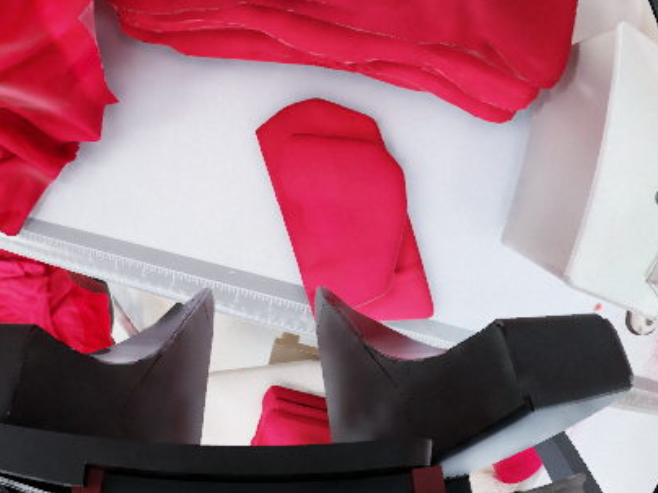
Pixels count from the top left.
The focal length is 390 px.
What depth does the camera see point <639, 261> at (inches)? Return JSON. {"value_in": 6.2}
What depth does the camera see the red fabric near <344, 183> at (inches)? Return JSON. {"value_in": 9.6}
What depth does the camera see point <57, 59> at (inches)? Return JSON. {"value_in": 6.1}
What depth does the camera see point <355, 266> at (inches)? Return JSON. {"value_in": 10.0}
